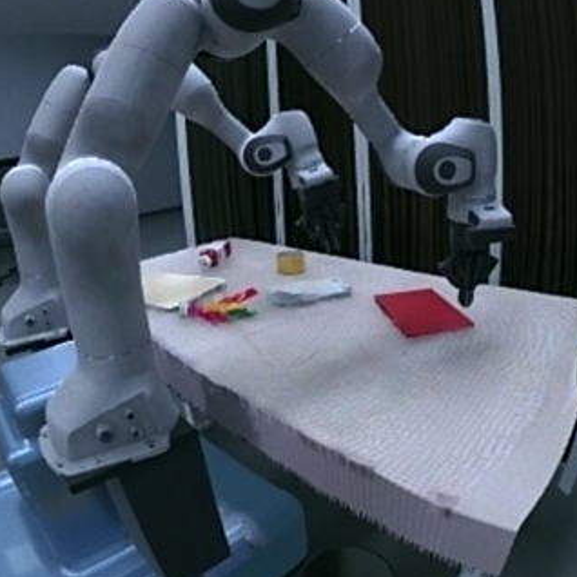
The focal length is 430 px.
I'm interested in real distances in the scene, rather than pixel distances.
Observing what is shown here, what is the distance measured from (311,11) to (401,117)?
97.5cm

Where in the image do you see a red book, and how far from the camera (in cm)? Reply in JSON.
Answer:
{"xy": [434, 314], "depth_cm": 89.1}

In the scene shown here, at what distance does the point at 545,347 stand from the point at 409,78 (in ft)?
3.350

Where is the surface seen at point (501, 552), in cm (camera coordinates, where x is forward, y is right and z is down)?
(40.1, 24.0, 32.2)

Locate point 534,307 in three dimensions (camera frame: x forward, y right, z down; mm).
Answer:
(889, 567, 61)

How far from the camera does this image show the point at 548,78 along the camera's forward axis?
0.905 meters

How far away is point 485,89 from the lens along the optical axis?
1.200 m

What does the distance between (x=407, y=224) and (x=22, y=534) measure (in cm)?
150.7

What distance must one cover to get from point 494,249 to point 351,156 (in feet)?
2.070

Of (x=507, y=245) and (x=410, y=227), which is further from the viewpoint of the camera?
(x=410, y=227)

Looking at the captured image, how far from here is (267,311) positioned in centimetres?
102.5

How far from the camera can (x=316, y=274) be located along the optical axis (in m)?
1.255

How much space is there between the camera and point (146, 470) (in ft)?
1.848

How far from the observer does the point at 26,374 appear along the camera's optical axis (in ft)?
2.273

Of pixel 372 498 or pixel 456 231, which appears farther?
pixel 456 231

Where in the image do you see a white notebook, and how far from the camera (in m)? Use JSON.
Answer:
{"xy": [307, 291], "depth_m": 1.100}

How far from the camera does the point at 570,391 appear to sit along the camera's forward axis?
58.2 centimetres

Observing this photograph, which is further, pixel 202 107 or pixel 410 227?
pixel 410 227

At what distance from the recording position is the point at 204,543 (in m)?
0.672
